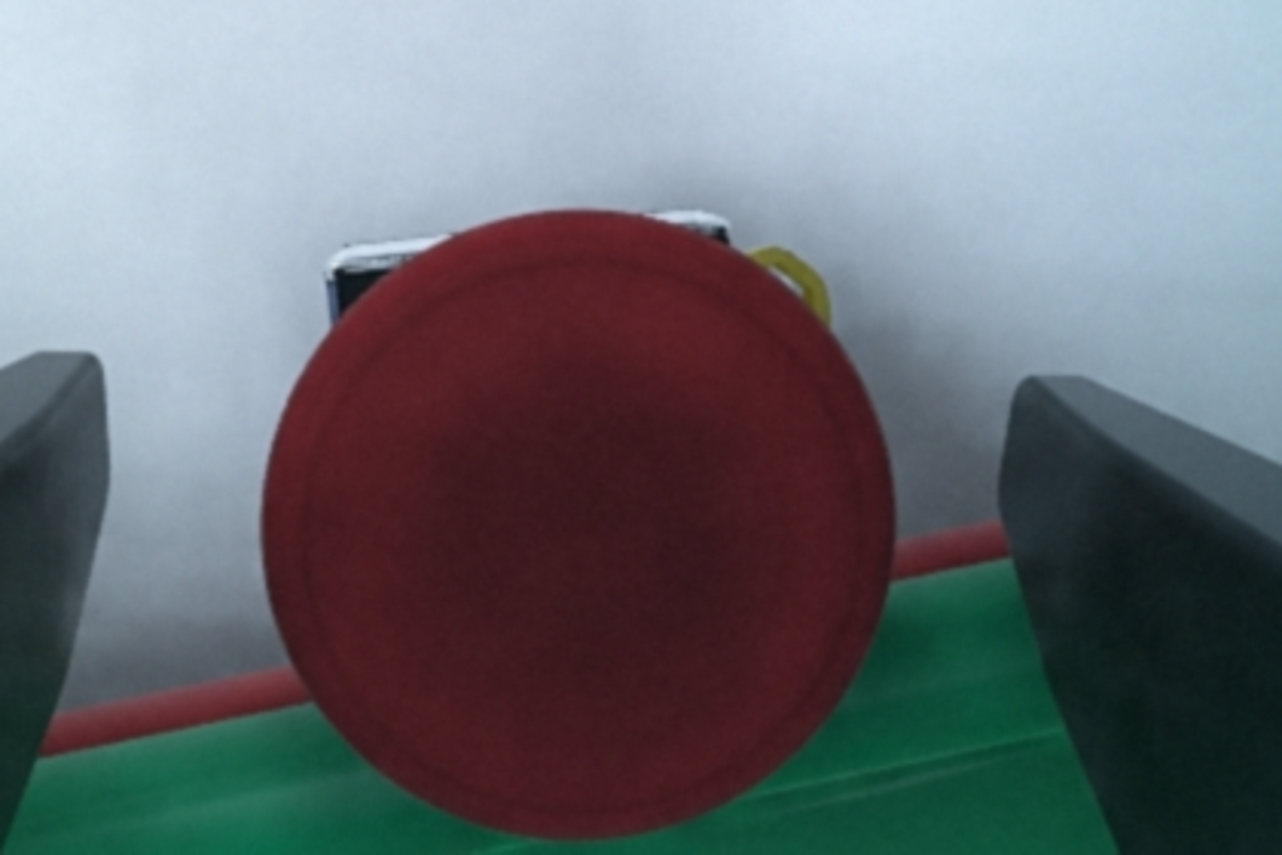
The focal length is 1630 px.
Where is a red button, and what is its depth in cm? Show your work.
Pixel: (682, 563)
Opposite edges: (260, 523), (896, 523)
Size in pixels = 896 - 260 = 636 px
True size ≈ 3.7 cm
Distance = focal length · true size / size in pixels = 1630 · 3.7 / 636 = 9.5 cm
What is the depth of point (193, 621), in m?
0.169
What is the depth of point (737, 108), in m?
0.168
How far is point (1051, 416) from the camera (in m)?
0.103
